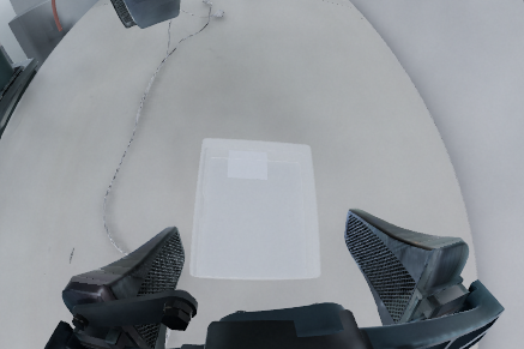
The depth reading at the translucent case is 16.5cm.
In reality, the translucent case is 8.9cm wide.
